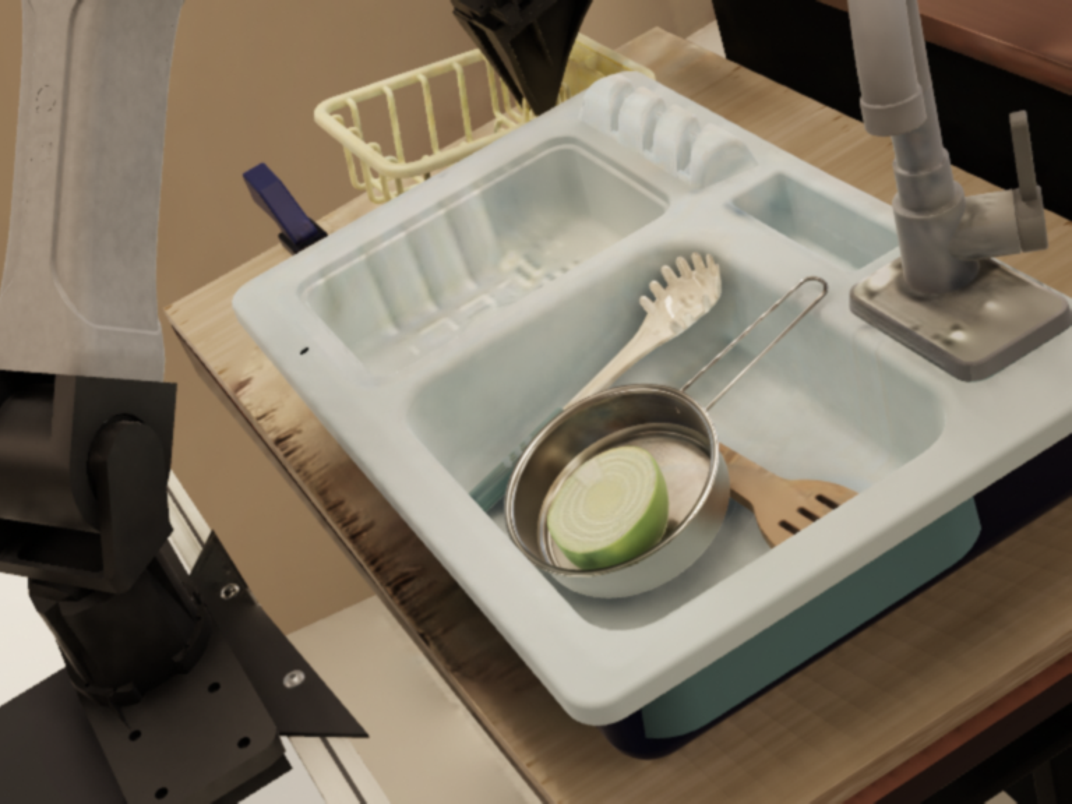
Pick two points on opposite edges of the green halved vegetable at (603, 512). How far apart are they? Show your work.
Actual span ≈ 5.3 cm
Edge pixels: (552, 538), (665, 481)
Apparent span = √((665 - 552)² + (538 - 481)²) = 127 px
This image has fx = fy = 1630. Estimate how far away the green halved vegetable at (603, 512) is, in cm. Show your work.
Depth = focal length · actual span / apparent span = 1630 · 5.3 / 127 = 68.0 cm
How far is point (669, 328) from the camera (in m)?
0.765
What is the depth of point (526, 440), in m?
0.771
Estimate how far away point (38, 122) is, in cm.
69.2
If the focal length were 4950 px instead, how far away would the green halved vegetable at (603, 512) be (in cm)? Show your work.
Depth = focal length · actual span / apparent span = 4950 · 5.3 / 127 = 206.6 cm
